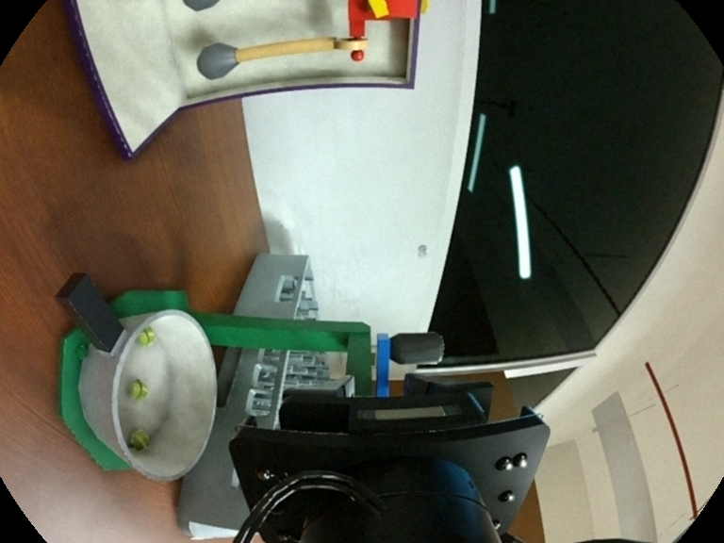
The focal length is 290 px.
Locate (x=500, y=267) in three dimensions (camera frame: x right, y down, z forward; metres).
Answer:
(0.361, -0.011, 0.691)

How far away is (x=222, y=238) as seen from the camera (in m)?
0.381

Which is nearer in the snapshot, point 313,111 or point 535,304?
point 313,111

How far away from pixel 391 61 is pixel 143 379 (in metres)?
0.364

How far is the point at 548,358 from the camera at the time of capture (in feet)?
3.317

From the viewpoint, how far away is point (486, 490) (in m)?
0.071

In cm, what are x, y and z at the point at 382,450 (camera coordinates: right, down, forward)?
(0.6, 4.9, 6.8)

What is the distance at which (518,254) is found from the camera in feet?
2.168

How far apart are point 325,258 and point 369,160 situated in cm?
23.7

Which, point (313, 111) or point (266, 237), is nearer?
point (313, 111)

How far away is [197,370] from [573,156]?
2.482ft

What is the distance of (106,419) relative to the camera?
107 mm

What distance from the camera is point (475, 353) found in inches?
38.04

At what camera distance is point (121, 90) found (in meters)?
0.137

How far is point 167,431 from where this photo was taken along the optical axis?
19.5 centimetres

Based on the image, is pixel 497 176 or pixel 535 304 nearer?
pixel 497 176

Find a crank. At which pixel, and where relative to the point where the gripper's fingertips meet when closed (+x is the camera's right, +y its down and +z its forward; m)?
(419, 347), offset (0.023, -0.026, -0.008)

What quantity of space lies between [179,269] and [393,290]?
0.491 m
